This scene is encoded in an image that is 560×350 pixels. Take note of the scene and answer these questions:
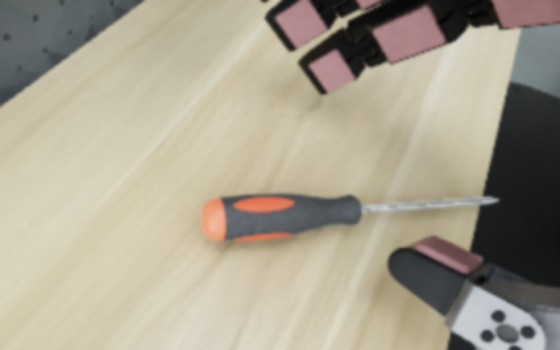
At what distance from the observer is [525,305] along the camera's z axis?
14.7 centimetres

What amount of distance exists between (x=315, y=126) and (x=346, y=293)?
11.8 centimetres

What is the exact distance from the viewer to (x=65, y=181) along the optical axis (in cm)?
21.6

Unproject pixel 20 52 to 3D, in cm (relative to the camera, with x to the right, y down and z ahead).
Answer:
(-17.5, -8.3, 23.9)

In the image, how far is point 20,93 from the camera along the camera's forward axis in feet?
0.811

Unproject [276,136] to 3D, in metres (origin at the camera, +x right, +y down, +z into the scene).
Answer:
(-0.006, -0.026, 0.272)

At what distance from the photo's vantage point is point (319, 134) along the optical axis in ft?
0.922

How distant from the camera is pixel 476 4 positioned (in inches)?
8.47

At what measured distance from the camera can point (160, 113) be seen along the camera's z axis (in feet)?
0.863

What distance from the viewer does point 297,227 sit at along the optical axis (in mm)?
214

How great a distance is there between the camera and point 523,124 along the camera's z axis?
680 millimetres

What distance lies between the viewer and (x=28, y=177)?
212 mm

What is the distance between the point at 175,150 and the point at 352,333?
14.6 centimetres

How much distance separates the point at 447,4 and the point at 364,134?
9.5 centimetres

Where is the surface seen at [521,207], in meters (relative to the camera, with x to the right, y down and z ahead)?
(0.300, 0.043, 0.577)
